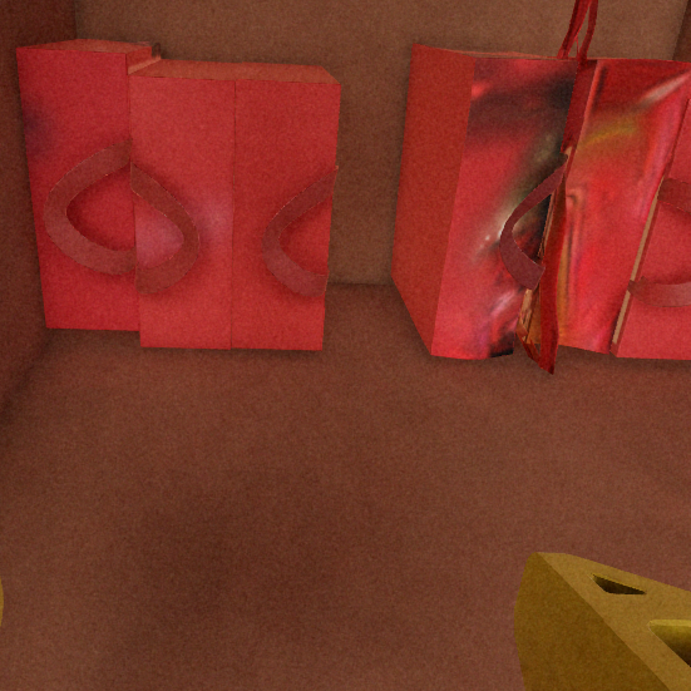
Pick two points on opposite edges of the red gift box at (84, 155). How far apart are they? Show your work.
Actual size ≈ 16.6 cm
Edges: (79, 328), (88, 39)
Apparent size = √((88 − 79)² + (328 − 39)²) = 289 px
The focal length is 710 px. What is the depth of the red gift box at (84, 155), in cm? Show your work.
Distance = focal length × actual size / apparent size = 710 × 16.6 / 289 = 40.8 cm
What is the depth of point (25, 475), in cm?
32.1
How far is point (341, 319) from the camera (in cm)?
51.0
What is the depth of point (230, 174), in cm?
40.0
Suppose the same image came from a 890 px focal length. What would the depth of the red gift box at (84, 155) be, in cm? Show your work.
Distance = focal length × actual size / apparent size = 890 × 16.6 / 289 = 51.1 cm
